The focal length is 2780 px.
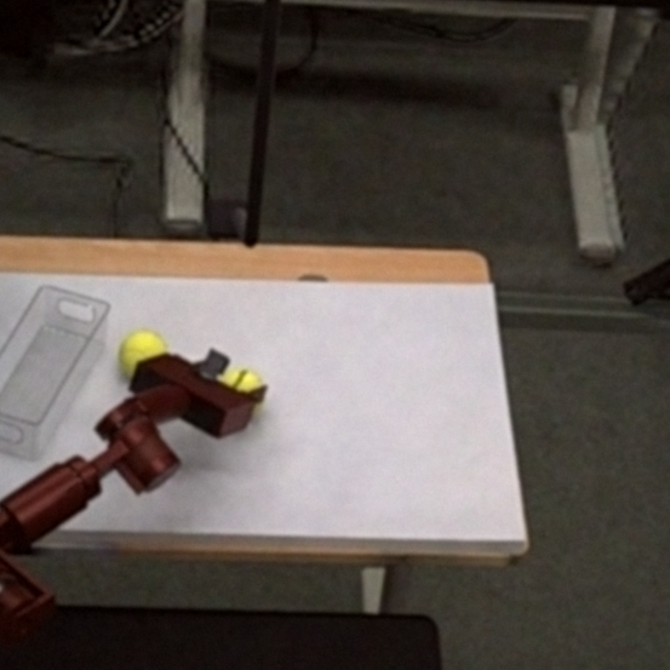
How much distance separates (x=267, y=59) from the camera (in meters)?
2.656

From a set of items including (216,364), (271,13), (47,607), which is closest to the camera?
(271,13)

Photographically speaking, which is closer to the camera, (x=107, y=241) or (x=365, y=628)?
(x=365, y=628)

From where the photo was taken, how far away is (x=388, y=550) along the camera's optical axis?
3.528 metres

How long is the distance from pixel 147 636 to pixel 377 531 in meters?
0.337

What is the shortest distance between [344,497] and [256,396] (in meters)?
0.174

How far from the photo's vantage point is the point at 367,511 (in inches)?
139.65

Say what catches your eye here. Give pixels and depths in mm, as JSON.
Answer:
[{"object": "clear plastic bin", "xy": [19, 400], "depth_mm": 3636}]

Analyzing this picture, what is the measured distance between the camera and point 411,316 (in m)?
3.836

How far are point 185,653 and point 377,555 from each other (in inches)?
11.20

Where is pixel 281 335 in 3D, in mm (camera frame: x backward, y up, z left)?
(-3786, 0, 72)

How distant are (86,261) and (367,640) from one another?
689mm

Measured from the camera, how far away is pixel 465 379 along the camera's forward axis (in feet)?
12.301

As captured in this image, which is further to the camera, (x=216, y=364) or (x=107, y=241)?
(x=107, y=241)

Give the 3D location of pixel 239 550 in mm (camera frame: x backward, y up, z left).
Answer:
(-3504, -272, 121)

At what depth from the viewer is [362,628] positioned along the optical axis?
11.949 ft

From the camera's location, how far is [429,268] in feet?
12.955

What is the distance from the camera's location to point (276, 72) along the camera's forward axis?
5439mm
